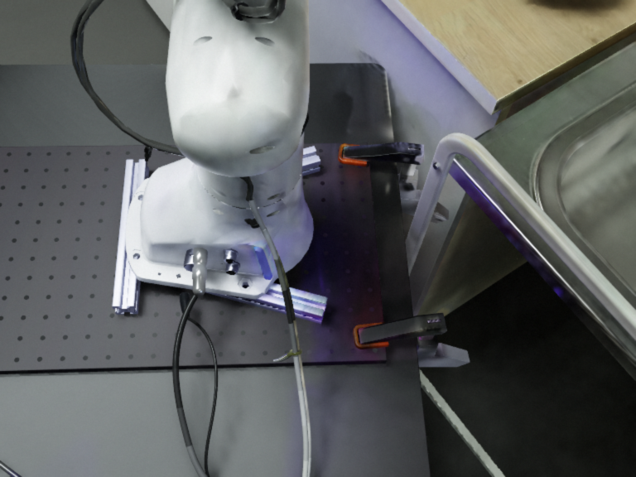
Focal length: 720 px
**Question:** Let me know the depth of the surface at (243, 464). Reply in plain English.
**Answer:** Along the camera's viewing axis, the surface at (243, 464) is 78.6 centimetres out.

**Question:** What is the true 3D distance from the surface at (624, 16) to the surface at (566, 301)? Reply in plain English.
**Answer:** Measured point to point, the surface at (624, 16) and the surface at (566, 301) are 39.5 centimetres apart.

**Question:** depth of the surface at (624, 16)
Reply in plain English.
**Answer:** The distance between the lens and the surface at (624, 16) is 89.8 centimetres.

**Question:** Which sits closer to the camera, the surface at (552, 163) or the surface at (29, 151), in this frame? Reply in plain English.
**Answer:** Looking at the surface at (552, 163) and the surface at (29, 151), the camera sits closer to the surface at (552, 163).

